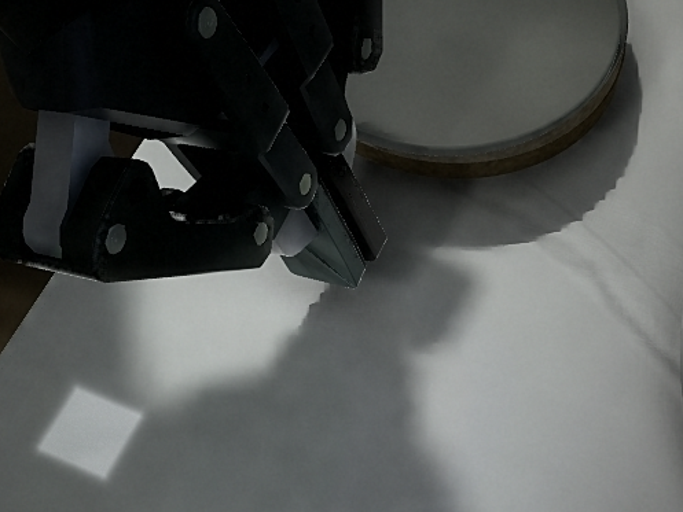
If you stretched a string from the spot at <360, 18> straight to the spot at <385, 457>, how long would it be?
About 10.7 centimetres.
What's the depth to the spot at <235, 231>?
About 29.1 centimetres.
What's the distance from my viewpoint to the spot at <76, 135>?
About 25.8 centimetres.
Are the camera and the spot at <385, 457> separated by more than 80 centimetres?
No.
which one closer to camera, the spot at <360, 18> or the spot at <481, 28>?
The spot at <360, 18>.
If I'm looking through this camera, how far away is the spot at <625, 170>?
About 39.3 centimetres.
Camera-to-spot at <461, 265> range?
About 37.4 centimetres.
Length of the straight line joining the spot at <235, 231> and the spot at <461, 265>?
About 9.9 centimetres.
